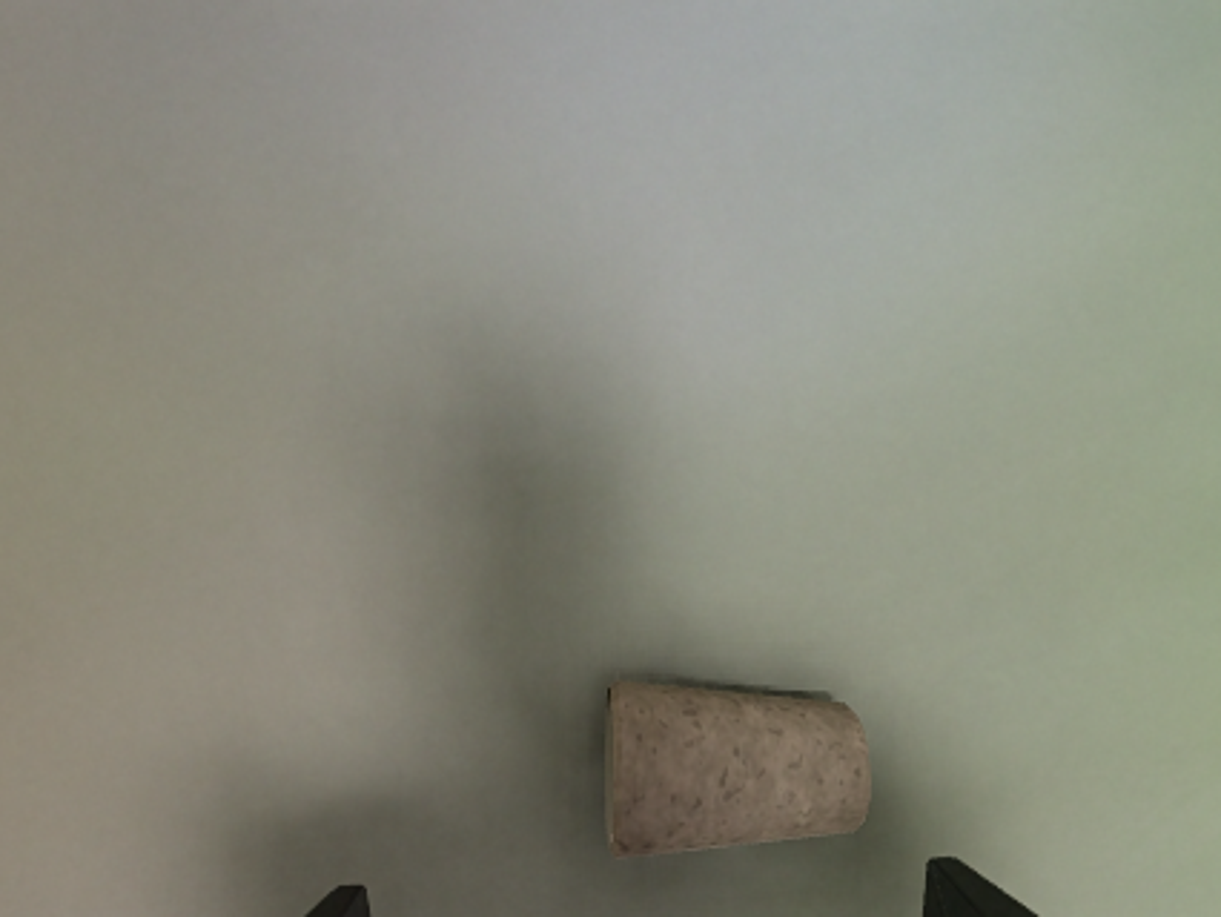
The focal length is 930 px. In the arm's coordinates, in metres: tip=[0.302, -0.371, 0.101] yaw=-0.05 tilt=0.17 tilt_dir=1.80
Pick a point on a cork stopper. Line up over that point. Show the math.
Cork stopper: at (660, 769)
Going straight down, the gripper lands at: (649, 841)
Gap right in the picture ≈ 0.002 m
Gap up in the picture ≈ 0.009 m
Picture right, in the arm's axes = (cos(yaw), sin(yaw)) = (cos(-0.05), sin(-0.05)) = (0.999, -0.050)
Picture up, in the arm's axes = (-sin(yaw), cos(yaw)) = (0.050, 0.999)
Move = gap right × picture right + gap up × picture up = 0.002 × (0.999, -0.050) + 0.009 × (0.050, 0.999) = (0.002, 0.009) m
New position = tip + move = (0.302, -0.371) + (0.002, 0.009) = (0.304, -0.362) m
Distance to move = √(0.002² + 0.009²) = 0.009 m
Lined up before the move (within 0.02 m)? 0.009 < 0.02, so yes
